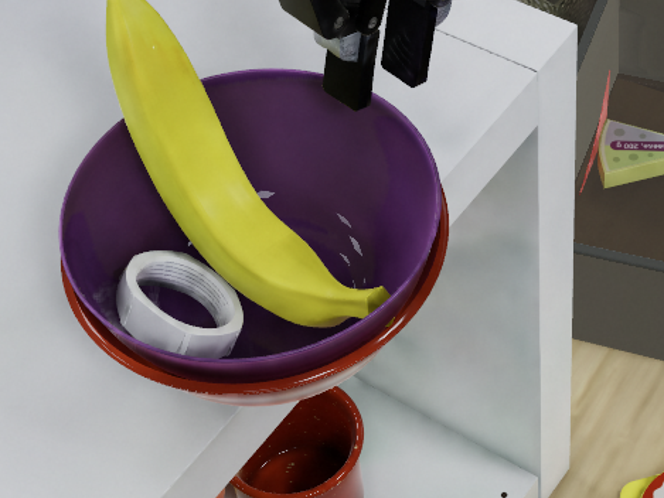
Prompt: Which one is closer up, the white plastic nut @ (143, 321) or point (579, 429)?
Response: The white plastic nut @ (143, 321)

Prompt: what is distance of the yellow banana @ (176, 128) to the camera
Response: 26.3 inches

Prompt: Report the point-to-point distance between the white plastic nut @ (143, 321) and point (579, 429).
Response: 21.6 inches

Prompt: Where along the depth axis is point (404, 45), counting from the camera?
Response: 26.7 inches

Prompt: In this image, which is closer: point (421, 491) or point (356, 242)?
Response: Point (356, 242)

Prompt: How much distance separates the camera from point (61, 344)?
Response: 27.8 inches

Prompt: distance camera point (288, 246)
Response: 26.6 inches

Prompt: Estimate how far from the lens point (385, 293) is.
Response: 25.1 inches

